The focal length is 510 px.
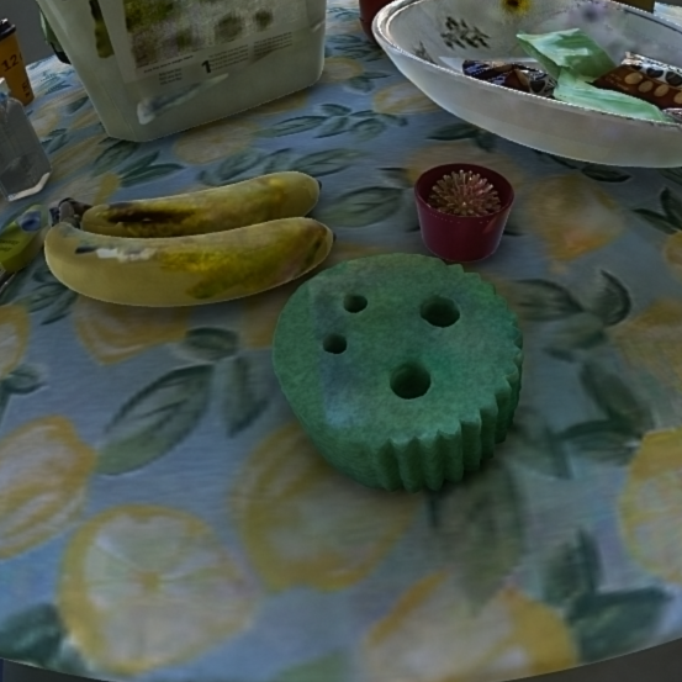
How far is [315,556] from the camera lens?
0.571 feet

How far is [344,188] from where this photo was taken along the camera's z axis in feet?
1.033

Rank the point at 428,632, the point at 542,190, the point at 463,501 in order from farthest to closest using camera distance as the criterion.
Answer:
the point at 542,190 > the point at 463,501 > the point at 428,632

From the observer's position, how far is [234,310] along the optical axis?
0.840 ft

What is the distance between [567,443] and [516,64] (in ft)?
0.940

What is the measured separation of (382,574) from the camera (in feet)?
0.550

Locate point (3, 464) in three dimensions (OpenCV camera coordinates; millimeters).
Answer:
(-168, 61, 208)

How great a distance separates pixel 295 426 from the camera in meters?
0.210

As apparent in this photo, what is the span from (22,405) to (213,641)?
0.162m

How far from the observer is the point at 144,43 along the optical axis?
32.1 centimetres

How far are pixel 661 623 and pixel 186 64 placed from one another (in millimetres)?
450

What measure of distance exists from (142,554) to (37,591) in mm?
53

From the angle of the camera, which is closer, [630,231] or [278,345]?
[278,345]

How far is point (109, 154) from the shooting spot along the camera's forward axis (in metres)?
0.395

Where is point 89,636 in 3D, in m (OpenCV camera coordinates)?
(-0.097, 0.115, 0.156)

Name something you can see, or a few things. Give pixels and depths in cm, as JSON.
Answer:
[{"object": "white compost pail", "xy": [201, 21], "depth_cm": 32.2}, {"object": "yellow fruit", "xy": [215, 234], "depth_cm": 24.5}, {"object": "green round sponge", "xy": [384, 402], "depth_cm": 17.0}]

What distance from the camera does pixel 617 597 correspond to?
149 mm

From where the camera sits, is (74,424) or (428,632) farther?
(74,424)
